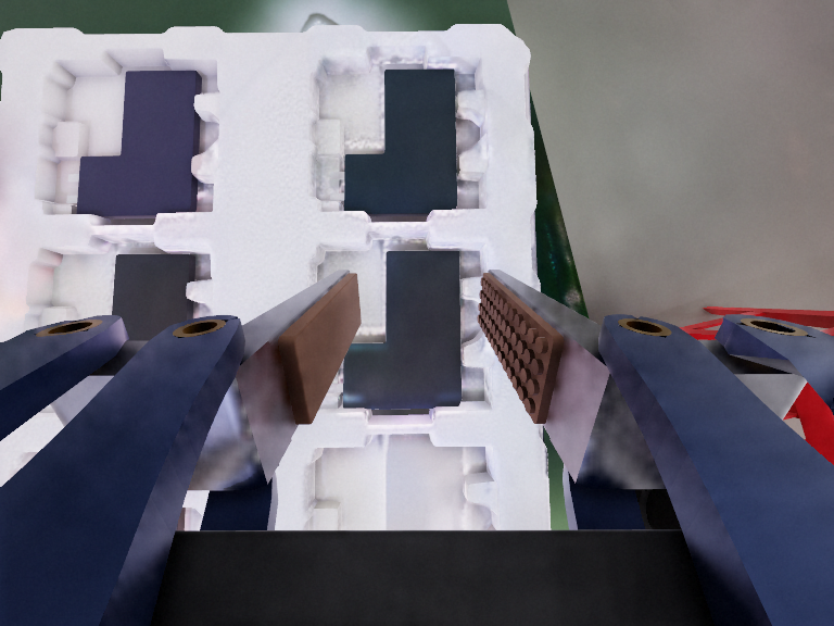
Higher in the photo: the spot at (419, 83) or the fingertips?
the spot at (419, 83)

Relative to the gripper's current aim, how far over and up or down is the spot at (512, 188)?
4.8 cm right / 4.2 cm up

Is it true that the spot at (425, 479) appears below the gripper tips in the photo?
yes

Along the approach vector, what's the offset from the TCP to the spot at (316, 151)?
6.3 cm

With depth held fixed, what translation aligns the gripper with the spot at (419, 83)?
0.1 cm right / 9.5 cm up

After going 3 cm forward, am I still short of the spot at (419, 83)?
yes

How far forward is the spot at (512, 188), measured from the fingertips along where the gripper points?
5.1 cm

